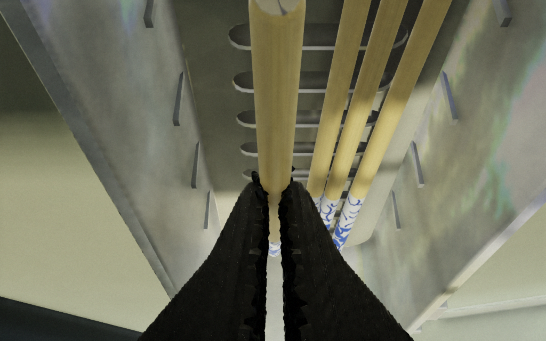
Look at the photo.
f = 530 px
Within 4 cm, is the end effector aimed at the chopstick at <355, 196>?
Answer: no
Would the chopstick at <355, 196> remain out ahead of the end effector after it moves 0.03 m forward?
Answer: yes
